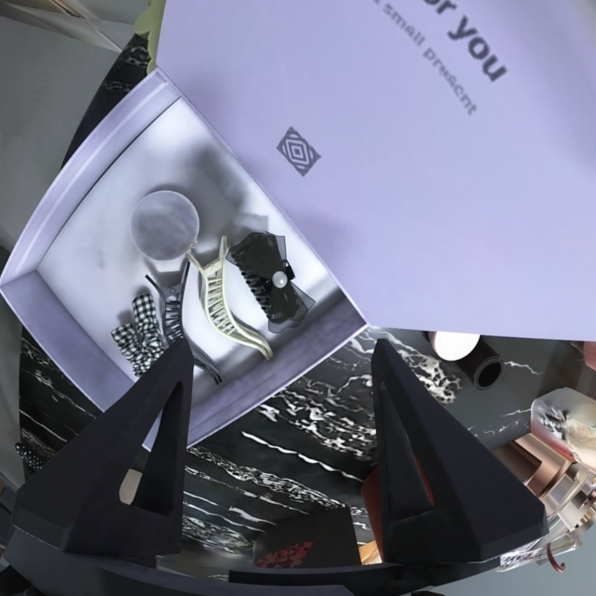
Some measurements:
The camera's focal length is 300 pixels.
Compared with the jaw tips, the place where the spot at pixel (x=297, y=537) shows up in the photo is lower.
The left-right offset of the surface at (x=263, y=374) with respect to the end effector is 0.8 inches left.
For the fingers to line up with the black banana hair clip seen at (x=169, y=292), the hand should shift 3.6 inches left.
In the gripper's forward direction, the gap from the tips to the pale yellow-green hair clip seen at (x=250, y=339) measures 3.4 inches.
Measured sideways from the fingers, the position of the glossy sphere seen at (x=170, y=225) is 3.1 inches left.
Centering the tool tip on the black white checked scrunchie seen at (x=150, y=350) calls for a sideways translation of 4.6 inches left.
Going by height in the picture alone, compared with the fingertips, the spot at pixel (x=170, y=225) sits higher.
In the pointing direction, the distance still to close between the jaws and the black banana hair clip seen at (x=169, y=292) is 3.9 inches.
